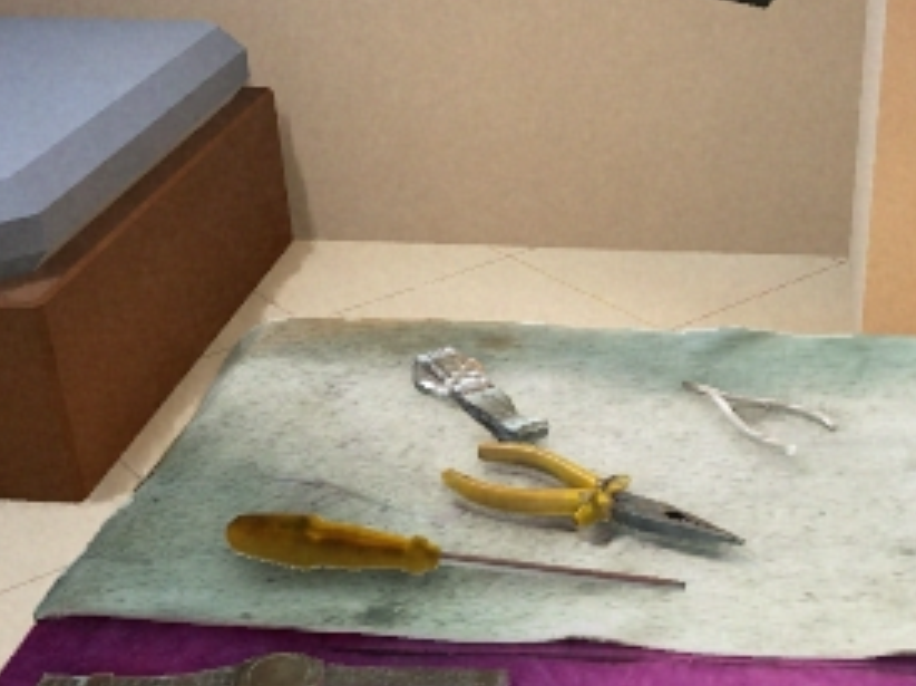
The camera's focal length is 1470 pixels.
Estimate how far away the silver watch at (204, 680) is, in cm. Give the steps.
True span ~ 20.0 cm
Opposite edges: (40, 680), (507, 680)
Span in pixels = 507 - 40 = 467 px
Distance from the camera = focal length * true span / span in pixels = 1470 * 20.0 / 467 = 63.0 cm
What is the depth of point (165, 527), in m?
0.734
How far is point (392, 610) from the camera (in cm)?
66.2
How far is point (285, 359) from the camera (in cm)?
89.0
